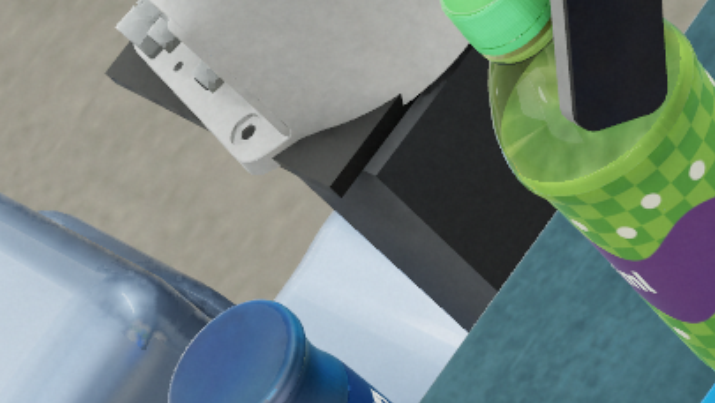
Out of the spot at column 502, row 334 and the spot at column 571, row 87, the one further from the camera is the spot at column 502, row 334.
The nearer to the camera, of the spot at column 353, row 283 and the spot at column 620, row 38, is the spot at column 620, row 38.
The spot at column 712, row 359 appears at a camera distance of 31.9 inches.
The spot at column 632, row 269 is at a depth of 30.6 inches.
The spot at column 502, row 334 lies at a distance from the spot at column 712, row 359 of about 5.5 inches.
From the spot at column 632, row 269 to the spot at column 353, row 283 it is 31.8 inches.
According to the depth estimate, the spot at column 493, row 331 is 37.0 inches from the camera.
